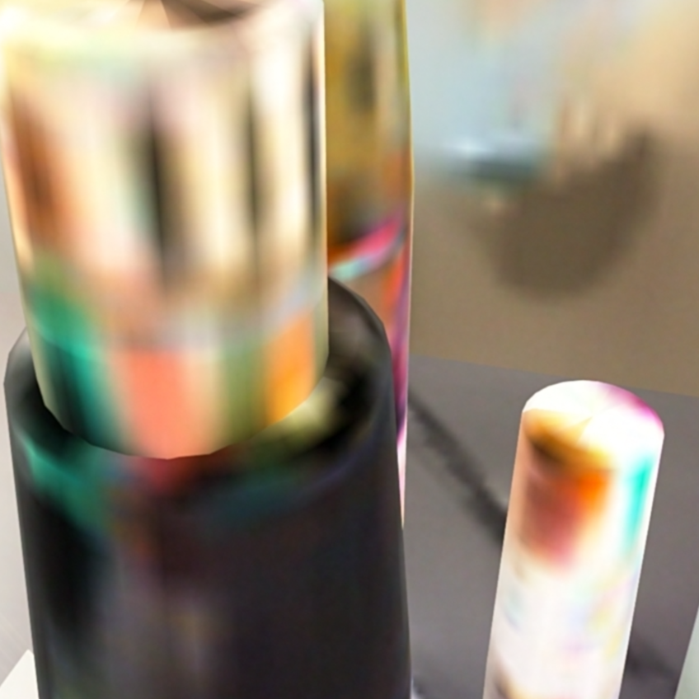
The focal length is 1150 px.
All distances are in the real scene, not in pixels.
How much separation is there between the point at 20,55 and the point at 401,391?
0.116 metres

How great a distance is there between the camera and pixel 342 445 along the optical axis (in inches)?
5.30

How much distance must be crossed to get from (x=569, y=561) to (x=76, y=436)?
2.59 inches

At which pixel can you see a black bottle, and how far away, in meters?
(186, 197), 0.111 meters

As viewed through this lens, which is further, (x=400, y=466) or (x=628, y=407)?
(x=400, y=466)

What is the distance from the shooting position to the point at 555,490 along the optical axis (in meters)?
0.145

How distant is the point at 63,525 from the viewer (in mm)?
137

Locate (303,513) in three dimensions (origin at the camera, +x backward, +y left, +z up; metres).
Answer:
(-0.135, 0.005, -0.019)

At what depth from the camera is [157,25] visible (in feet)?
0.350

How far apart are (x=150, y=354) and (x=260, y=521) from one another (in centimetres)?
2.5

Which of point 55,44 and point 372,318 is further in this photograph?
point 372,318

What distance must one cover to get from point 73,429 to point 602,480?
6.4cm

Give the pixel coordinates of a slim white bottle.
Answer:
(565,427)

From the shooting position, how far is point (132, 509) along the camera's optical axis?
5.11 inches

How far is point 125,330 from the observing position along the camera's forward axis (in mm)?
118

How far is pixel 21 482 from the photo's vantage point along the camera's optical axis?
0.466 ft

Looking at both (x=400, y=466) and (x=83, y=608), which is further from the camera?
(x=400, y=466)

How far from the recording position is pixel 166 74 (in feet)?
0.343

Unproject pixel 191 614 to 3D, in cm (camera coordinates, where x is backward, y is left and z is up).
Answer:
(-13.7, 1.9, -3.2)
